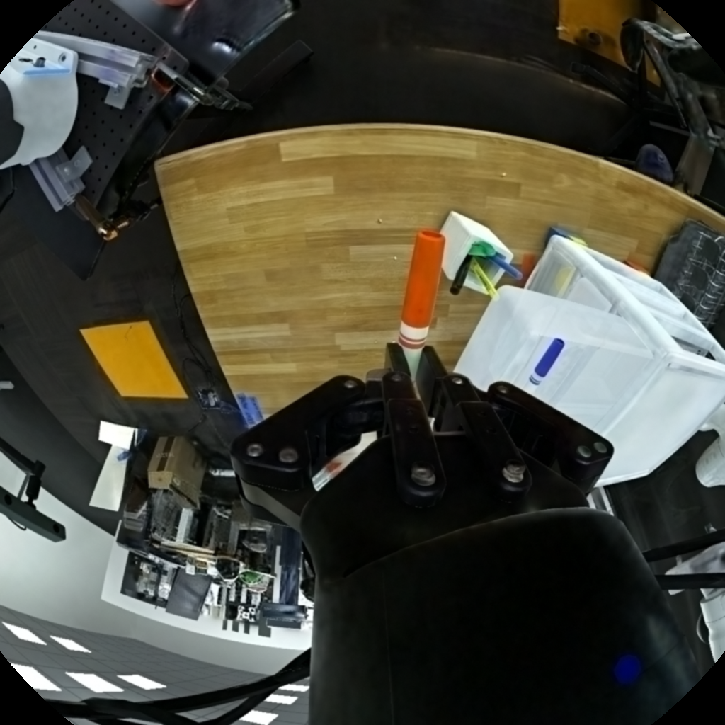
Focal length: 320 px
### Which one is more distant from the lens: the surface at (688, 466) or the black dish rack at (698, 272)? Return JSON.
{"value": "surface at (688, 466)"}

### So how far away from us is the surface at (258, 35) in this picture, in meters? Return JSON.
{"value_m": 0.222}

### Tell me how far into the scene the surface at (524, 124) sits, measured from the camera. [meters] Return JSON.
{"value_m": 0.843}

